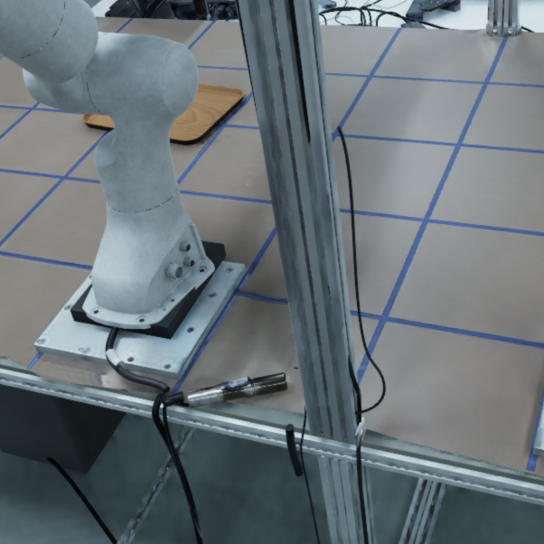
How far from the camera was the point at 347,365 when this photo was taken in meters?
1.025

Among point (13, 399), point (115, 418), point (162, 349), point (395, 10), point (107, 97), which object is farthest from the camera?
point (395, 10)

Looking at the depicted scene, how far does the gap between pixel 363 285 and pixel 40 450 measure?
106.1 cm

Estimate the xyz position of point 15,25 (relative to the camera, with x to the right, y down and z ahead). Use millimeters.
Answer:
(-279, -269, 955)

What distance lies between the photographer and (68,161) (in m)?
1.769

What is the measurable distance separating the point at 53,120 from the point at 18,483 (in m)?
0.852

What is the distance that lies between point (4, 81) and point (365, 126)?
92.7cm

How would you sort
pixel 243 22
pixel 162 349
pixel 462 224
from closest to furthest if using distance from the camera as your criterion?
pixel 243 22 → pixel 162 349 → pixel 462 224

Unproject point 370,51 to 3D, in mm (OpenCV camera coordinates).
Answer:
(220, -493, 1963)

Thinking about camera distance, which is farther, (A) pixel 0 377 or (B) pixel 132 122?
(A) pixel 0 377

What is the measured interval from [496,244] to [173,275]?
511 mm

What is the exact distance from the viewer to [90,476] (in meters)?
2.046

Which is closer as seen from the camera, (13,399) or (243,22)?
(243,22)

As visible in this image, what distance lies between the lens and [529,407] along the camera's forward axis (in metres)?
1.123

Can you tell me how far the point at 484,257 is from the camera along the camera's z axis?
1.364 metres

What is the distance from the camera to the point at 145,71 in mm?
1119

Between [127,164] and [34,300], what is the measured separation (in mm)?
343

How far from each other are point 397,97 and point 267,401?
2.766 feet

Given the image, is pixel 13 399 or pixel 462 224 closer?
pixel 462 224

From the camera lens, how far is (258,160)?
5.489 feet

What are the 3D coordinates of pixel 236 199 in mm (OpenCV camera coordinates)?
(-65, -131, 1581)

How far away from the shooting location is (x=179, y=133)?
1.789 m

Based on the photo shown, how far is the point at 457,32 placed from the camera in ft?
6.485
